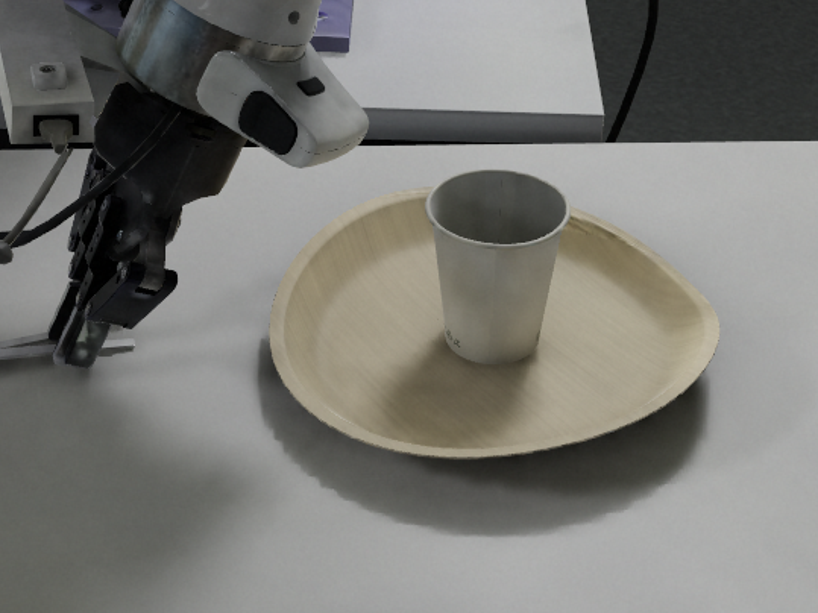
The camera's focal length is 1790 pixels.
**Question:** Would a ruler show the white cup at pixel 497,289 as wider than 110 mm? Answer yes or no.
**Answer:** no

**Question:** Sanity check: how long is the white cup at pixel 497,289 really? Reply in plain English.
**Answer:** Taking its longest dimension, the white cup at pixel 497,289 measures about 108 mm.

